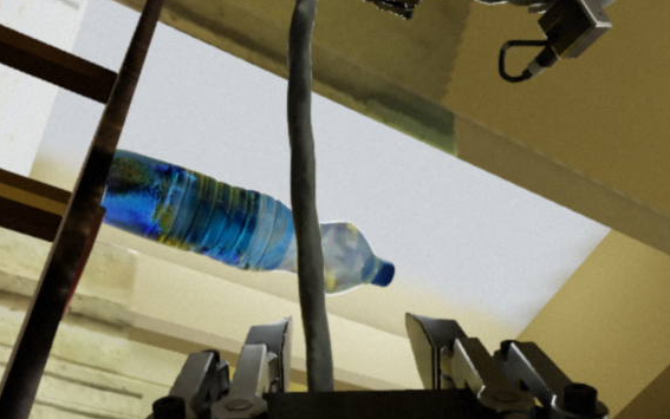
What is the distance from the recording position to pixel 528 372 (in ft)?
0.454

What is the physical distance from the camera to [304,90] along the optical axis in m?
0.339

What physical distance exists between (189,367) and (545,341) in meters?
2.074

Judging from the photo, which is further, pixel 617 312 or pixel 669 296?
pixel 617 312

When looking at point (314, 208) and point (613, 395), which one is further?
point (613, 395)

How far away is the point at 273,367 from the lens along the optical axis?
0.164 m

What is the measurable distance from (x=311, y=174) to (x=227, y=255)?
0.887ft

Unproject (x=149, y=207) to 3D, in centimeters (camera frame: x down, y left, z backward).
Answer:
(-0.2, 16.0, -53.1)

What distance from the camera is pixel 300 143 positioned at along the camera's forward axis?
1.068 feet

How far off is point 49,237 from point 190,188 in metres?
0.273

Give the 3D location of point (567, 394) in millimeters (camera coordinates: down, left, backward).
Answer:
(34, -43, -116)

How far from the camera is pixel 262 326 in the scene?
19.7 cm

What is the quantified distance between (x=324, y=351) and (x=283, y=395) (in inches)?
5.91

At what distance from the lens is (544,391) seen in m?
0.128

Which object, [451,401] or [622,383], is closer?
[451,401]

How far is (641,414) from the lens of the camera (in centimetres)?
174.9

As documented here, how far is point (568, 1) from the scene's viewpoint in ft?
1.597
